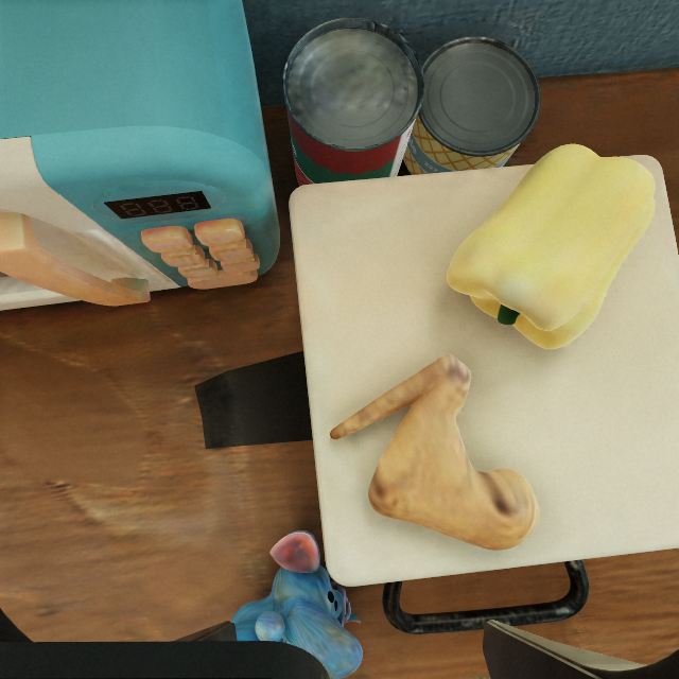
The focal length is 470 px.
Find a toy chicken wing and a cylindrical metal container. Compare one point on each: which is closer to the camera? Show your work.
Toy chicken wing: pixel (473, 499), depth ≈ 15.0 cm
Cylindrical metal container: pixel (373, 89), depth ≈ 21.5 cm
Comparison: 15.0 < 21.5
Closer to the camera: toy chicken wing
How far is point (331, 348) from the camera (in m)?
0.18
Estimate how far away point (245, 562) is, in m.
0.26
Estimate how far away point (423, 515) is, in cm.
15.2
